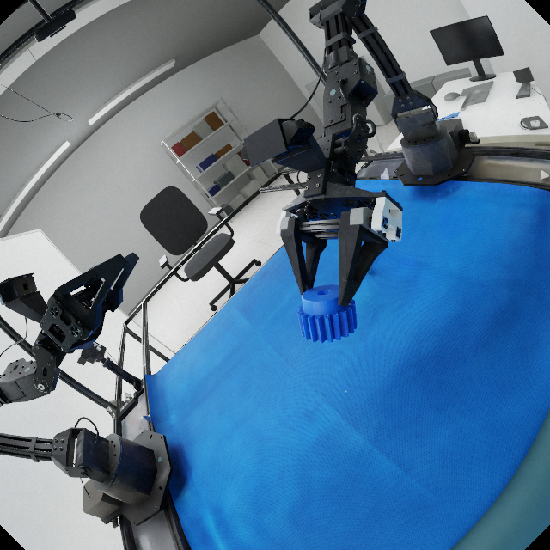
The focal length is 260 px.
**Question:** Which one's nearer, the blue gear at (316, 303) or the surface at (217, 328)?
**Answer:** the blue gear at (316, 303)

**Question:** How far from the camera would you say the surface at (467, 185) is?
**Answer:** about 41.2 cm

**Question:** What's the distance from my viewpoint to the surface at (333, 125)?
**Answer:** about 27.9 cm

